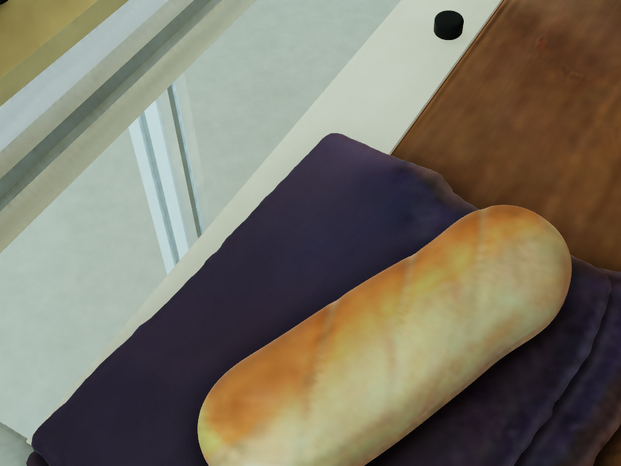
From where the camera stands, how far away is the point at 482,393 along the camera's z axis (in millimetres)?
204

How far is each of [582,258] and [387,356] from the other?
3.42 inches

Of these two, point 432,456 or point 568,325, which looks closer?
point 432,456

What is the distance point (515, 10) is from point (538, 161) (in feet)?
0.241

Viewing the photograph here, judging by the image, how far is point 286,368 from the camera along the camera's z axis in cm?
17.9

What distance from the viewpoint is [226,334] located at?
0.216m

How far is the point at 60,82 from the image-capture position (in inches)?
9.09

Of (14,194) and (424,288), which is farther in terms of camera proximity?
(14,194)

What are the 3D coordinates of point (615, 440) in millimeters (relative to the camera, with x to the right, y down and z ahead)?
(72, 49, 208)

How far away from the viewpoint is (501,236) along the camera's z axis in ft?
0.657

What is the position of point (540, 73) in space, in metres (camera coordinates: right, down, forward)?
(0.076, -0.052, 0.291)

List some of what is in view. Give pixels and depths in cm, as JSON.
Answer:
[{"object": "bread", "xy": [381, 333], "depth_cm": 18.4}]

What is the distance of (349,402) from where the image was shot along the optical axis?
0.176 meters

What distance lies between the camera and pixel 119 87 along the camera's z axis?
27.0 cm

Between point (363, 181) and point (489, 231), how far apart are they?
5.3cm

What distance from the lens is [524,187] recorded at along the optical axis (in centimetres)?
26.0

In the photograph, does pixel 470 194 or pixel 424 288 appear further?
pixel 470 194

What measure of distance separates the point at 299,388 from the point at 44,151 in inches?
4.92
